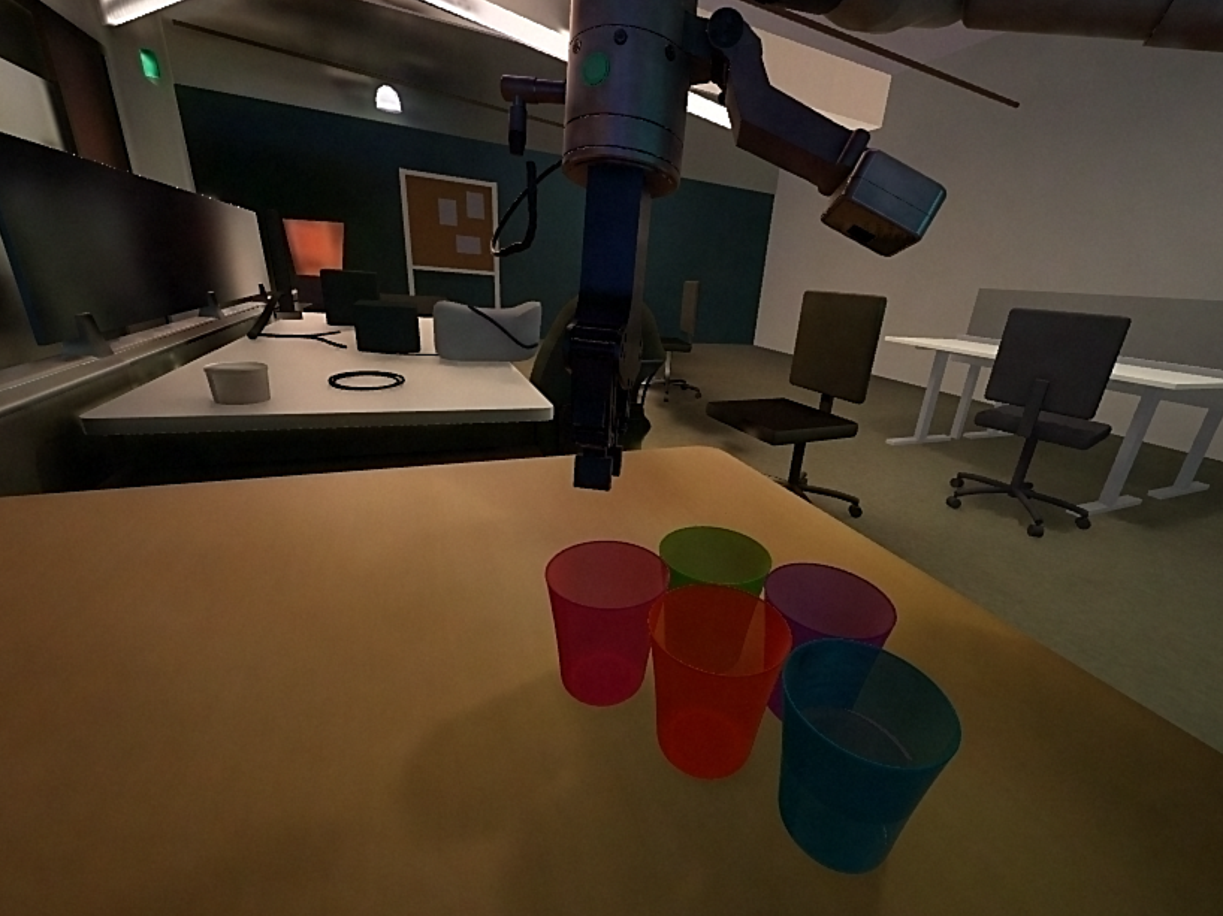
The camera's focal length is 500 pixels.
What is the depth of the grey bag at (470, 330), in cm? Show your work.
Real size ≈ 26.3 cm
Edges: (433, 330), (539, 332)
Size in pixels = √((539 − 433)² + (332 − 330)²) = 106 px
Depth = focal length × real size ÷ size in pixels = 500 × 26.3 ÷ 106 = 124.1 cm
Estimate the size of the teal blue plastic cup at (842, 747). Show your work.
Real size ≈ 9.7 cm
Edges: (788, 831), (901, 659)
Size in pixels = √((901 − 788)² + (831 − 659)²) = 206 px
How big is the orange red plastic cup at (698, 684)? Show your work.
Real size ≈ 9.7 cm
Edges: (669, 760), (736, 589)
Size in pixels = √((736 − 669)² + (760 − 589)²) = 184 px
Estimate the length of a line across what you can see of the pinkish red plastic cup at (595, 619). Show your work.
Real size ≈ 9.8 cm
Edges: (575, 697), (616, 541)
Size in pixels = √((616 − 575)² + (697 − 541)²) = 161 px
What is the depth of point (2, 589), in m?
0.36
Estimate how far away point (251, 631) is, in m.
0.34
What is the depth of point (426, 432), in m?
1.04
